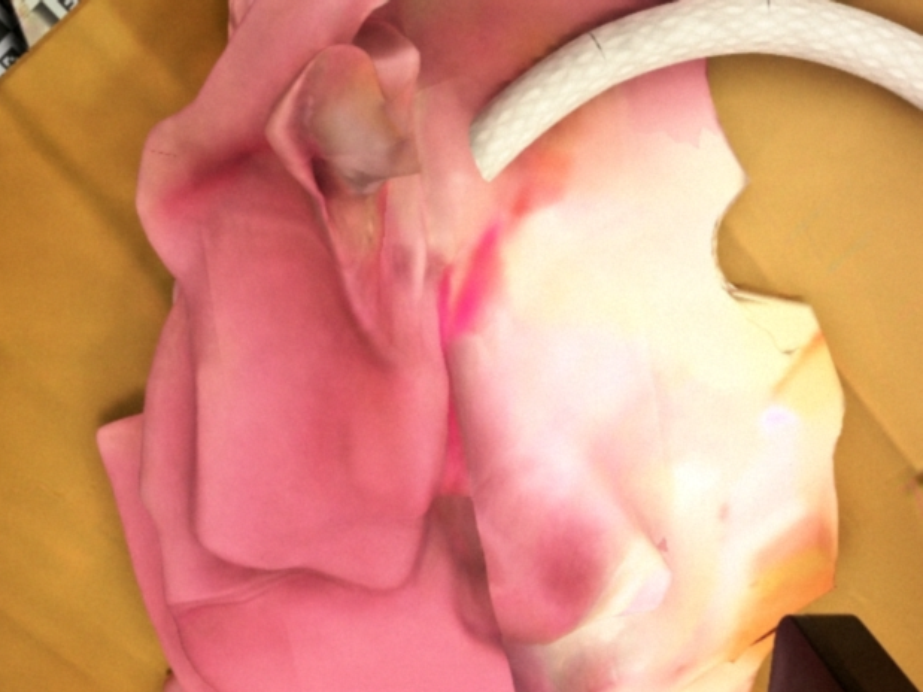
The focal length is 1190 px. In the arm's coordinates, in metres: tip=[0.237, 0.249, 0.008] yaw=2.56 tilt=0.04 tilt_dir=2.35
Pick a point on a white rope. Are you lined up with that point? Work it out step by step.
White rope: at (650, 35)
Going straight down, the gripper lands at: (350, 382)
Offset right in the picture ≈ 0.067 m
Offset up in the picture ≈ 0.062 m
Picture right, in the arm's axes = (cos(yaw), sin(yaw)) = (cos(2.56), sin(2.56)) = (-0.836, 0.549)
Picture up, in the arm's axes = (-sin(yaw), cos(yaw)) = (-0.549, -0.836)
Move = offset right × picture right + offset up × picture up = 0.067 × (-0.836, 0.549) + 0.062 × (-0.549, -0.836) = (-0.090, -0.015) m
Goal = tip + move = (0.237, 0.249) + (-0.090, -0.015) = (0.147, 0.234) m
Distance to move = √((-0.090)² + (-0.015)²) = 0.091 m
Lined up (within 0.02 m)? 0.091 ≥ 0.02, so no
